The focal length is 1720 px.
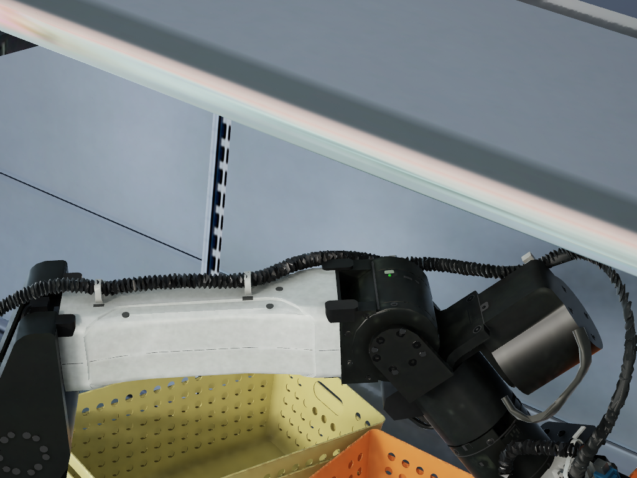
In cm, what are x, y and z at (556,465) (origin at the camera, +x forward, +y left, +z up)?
(115.4, -16.0, -15.2)

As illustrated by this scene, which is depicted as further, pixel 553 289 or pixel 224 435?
pixel 224 435

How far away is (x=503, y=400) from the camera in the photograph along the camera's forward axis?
3.704 feet

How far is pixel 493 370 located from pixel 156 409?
55.0 centimetres

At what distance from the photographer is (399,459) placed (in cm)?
155.6

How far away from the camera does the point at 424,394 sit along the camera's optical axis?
1133 mm

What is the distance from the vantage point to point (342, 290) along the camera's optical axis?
113.8 centimetres

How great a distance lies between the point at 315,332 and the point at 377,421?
0.510m

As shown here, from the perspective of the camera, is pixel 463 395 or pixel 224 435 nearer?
pixel 463 395

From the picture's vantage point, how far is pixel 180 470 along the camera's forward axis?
5.469 ft

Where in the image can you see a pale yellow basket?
(336, 404)

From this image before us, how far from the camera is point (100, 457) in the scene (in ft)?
5.265

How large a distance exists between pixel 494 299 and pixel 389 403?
0.100 meters

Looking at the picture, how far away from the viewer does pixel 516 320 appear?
1113 mm

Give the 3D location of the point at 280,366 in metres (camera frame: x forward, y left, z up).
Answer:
(1.112, 0.024, -0.083)

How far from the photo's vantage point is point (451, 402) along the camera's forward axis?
3.711 feet

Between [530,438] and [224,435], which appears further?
[224,435]

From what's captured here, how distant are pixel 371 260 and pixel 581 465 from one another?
7.63 inches
